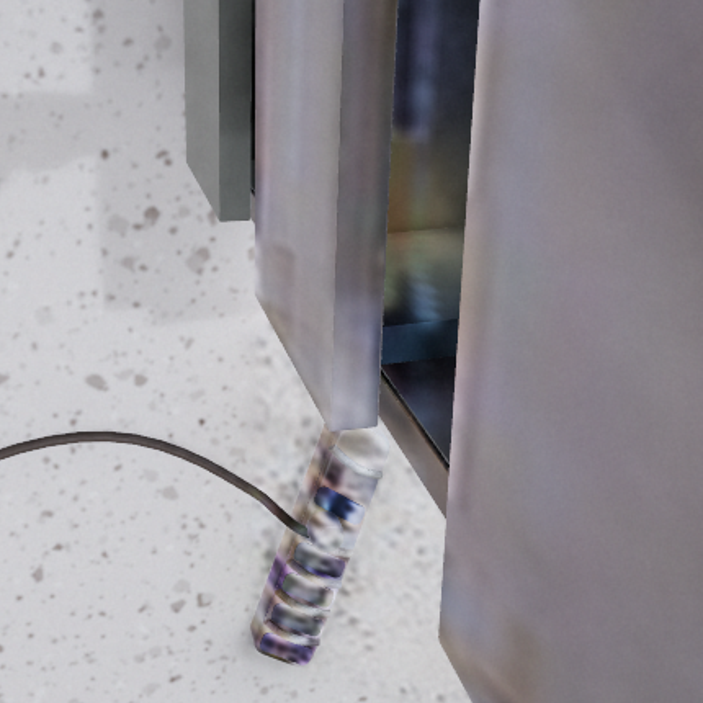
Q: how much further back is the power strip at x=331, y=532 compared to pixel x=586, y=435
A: roughly 74.9 centimetres
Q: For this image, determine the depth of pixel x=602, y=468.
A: roughly 21.2 centimetres
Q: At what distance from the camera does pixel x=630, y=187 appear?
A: roughly 19.1 centimetres
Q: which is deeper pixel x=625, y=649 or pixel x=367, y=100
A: pixel x=367, y=100
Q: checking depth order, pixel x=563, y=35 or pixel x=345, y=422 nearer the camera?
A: pixel x=563, y=35
